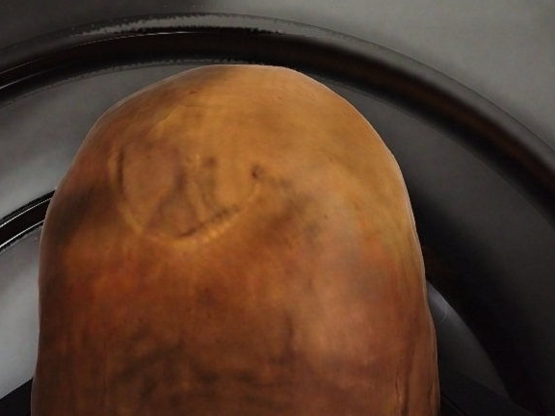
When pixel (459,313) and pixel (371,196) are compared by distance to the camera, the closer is pixel (371,196).
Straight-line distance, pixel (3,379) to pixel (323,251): 8.5 cm.
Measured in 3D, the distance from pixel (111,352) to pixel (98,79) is 8.6 cm.
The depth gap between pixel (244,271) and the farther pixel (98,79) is 7.5 cm.
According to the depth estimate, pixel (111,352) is 9.4 cm from the camera.
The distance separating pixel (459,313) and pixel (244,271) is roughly 8.2 cm.
